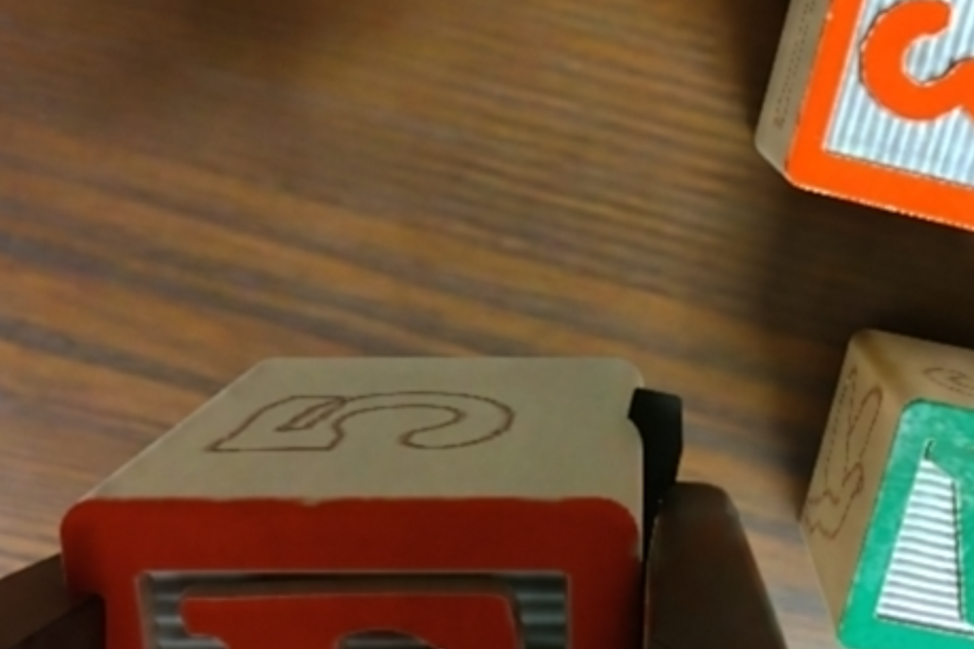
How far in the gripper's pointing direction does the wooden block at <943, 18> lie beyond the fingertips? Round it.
2 inches.

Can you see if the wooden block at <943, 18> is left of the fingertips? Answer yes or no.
No.

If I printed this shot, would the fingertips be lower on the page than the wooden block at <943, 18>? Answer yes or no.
Yes.

